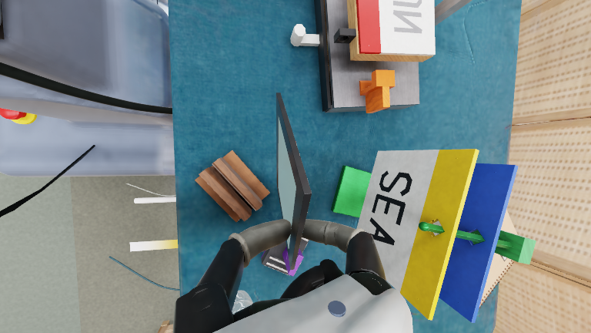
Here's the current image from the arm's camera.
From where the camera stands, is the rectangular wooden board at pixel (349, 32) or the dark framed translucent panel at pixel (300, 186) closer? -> The dark framed translucent panel.
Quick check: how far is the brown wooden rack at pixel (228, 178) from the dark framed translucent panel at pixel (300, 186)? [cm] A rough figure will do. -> 18 cm.
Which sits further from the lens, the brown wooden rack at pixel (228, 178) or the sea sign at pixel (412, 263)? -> The brown wooden rack.
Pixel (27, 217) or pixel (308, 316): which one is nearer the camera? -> Pixel (308, 316).
